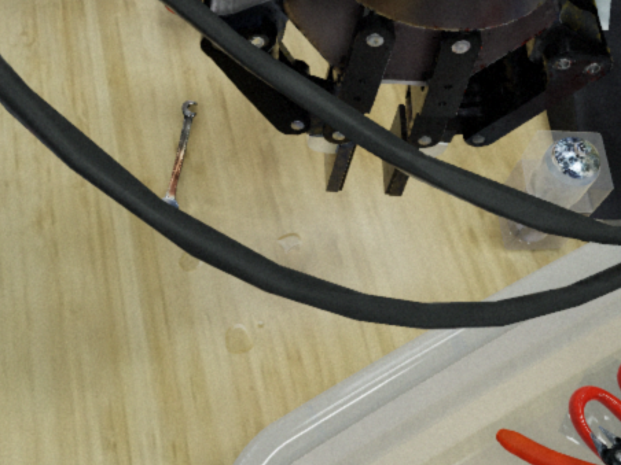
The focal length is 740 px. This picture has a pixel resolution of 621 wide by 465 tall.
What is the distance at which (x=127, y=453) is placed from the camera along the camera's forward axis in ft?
1.274

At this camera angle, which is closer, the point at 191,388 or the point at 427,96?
the point at 427,96

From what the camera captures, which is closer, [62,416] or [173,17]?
[62,416]

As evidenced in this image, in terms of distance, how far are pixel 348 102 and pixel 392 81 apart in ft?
0.053

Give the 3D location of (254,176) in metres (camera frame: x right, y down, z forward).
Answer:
(-0.036, -0.036, 0.472)

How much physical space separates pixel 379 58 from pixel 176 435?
25.3 centimetres

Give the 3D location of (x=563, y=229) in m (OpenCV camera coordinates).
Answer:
(0.049, -0.001, 0.142)

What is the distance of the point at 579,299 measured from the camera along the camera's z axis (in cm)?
14.0

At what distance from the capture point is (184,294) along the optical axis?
432mm

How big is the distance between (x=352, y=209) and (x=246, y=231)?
2.71 inches

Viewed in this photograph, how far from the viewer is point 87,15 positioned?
52.1 cm

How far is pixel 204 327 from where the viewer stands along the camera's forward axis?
42.3cm

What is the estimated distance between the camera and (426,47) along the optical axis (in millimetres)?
229

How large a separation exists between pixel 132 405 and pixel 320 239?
0.482 feet

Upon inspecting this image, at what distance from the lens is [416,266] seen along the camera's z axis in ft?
1.485

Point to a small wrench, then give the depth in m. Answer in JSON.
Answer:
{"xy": [171, 188], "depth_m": 0.459}

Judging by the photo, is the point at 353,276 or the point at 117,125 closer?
the point at 353,276

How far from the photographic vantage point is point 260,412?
1.326 ft
